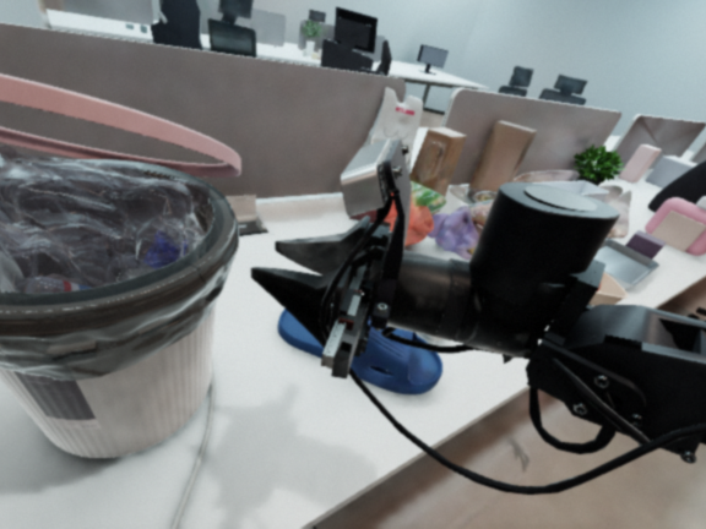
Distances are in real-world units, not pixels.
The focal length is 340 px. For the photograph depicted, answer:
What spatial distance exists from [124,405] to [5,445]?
0.180m

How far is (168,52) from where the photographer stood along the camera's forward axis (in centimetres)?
60.8

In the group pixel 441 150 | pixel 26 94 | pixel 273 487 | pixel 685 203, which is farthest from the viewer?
pixel 685 203

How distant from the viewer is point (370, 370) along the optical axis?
0.516 m

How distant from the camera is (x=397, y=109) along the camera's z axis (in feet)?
2.961

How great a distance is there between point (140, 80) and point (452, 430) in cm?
78.8

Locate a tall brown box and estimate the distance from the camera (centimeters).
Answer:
(505, 150), 117.7 centimeters

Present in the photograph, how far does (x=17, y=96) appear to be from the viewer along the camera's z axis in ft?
0.545

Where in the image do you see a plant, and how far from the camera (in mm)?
[592,175], 1587 mm

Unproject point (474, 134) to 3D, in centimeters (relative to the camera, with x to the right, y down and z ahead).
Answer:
(41.2, -44.5, 119.1)

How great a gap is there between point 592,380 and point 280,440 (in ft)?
1.195

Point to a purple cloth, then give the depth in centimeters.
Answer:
(452, 230), 88.0 centimeters

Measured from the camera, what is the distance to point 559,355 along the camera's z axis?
0.199 m

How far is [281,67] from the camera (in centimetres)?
72.8

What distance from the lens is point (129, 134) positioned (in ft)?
2.129

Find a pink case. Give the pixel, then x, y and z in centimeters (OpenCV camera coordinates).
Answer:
(690, 233), at (115.4, -10.7, 122.9)

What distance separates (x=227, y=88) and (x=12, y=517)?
71.6 cm

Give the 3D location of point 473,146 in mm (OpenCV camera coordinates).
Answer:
(420, -415, 1225)

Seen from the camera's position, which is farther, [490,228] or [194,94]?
[194,94]

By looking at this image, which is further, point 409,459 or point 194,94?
point 194,94

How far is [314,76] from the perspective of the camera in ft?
2.548

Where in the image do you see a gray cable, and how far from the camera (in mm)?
[179,513], 339 mm
